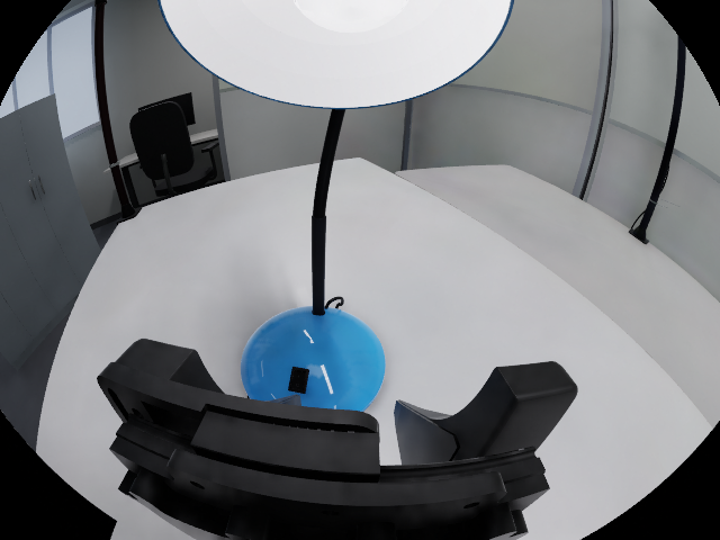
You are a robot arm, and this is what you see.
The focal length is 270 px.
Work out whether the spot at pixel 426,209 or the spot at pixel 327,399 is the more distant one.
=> The spot at pixel 426,209 is the farther one.
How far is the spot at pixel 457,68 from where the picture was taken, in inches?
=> Roughly 3.2 in.
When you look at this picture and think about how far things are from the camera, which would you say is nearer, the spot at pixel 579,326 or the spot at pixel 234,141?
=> Closer: the spot at pixel 579,326
